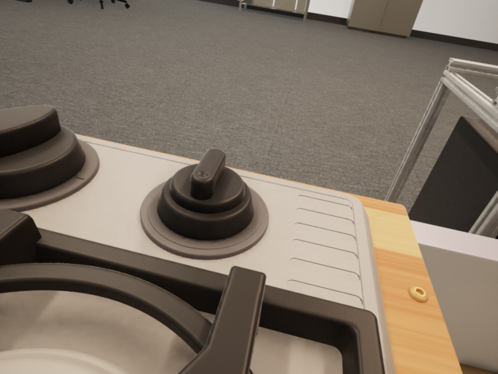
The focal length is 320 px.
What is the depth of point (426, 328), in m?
0.11
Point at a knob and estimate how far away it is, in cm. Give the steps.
Position in the image: (226, 210)
Opposite edges: (169, 229), (241, 178)
Span in the image = √((241 − 169)² + (229 − 178)²) = 88 px
Physical span ≈ 3.1 cm
Distance = focal length × physical span / span in the image = 320 × 3.1 / 88 = 11.3 cm
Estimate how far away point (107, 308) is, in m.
0.09
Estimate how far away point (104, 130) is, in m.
1.27
